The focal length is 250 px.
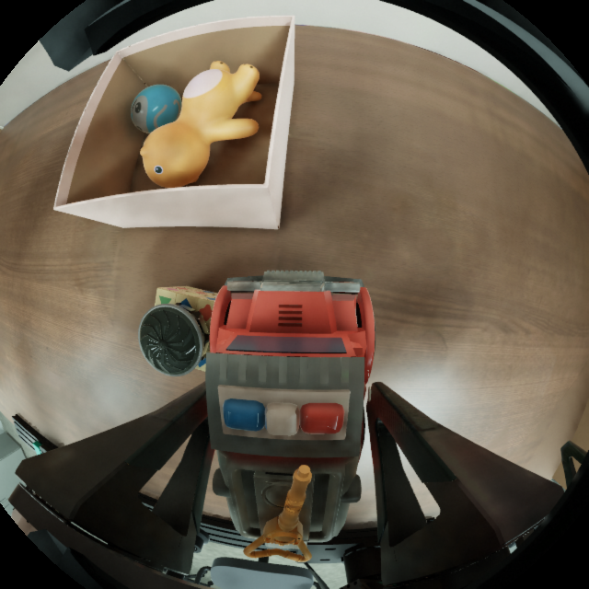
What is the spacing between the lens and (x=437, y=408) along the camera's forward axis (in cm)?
23.3

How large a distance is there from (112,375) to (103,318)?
0.235 feet

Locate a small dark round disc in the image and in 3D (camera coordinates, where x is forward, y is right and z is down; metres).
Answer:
[167, 326], at (0.146, -0.083, 0.021)

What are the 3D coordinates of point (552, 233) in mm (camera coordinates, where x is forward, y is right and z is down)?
(217, 384, -91)

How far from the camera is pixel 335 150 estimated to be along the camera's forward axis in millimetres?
220

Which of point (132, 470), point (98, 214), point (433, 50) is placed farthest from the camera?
point (433, 50)

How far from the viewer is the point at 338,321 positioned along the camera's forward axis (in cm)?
8.2

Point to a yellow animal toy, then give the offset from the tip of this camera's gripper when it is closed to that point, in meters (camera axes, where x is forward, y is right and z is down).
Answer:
(209, 96), offset (0.058, -0.070, -0.206)

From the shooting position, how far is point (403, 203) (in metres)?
0.22

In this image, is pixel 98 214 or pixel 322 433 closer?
pixel 322 433

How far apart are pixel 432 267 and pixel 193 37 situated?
1.090 feet

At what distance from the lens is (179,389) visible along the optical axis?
23.7 cm

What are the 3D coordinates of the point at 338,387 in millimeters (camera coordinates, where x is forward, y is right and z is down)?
(52, 10, 21)

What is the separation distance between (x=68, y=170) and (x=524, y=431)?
661 mm

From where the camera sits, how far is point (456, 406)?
233 millimetres

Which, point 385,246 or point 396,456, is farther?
point 385,246

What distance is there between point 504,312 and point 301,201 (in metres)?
0.27

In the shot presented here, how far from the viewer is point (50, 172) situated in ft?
0.74

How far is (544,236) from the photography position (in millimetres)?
218
